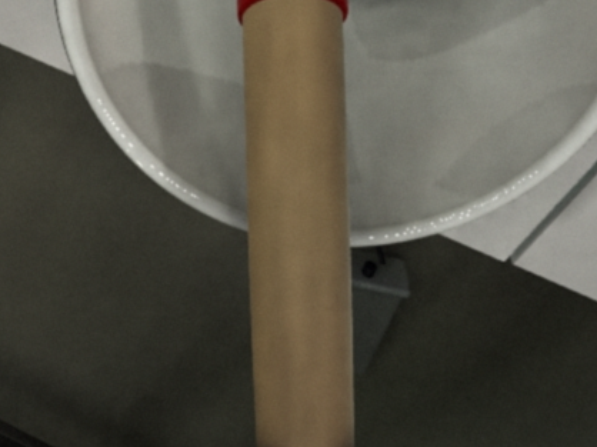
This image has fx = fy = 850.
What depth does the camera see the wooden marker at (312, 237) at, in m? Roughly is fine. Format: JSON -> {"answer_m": 0.11}
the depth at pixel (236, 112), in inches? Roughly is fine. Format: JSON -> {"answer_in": 6}
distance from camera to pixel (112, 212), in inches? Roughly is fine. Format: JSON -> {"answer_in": 47}
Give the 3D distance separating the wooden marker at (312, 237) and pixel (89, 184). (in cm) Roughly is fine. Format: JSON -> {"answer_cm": 110}
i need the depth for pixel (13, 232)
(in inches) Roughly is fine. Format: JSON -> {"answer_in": 48}
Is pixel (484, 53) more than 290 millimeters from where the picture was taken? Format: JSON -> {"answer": false}
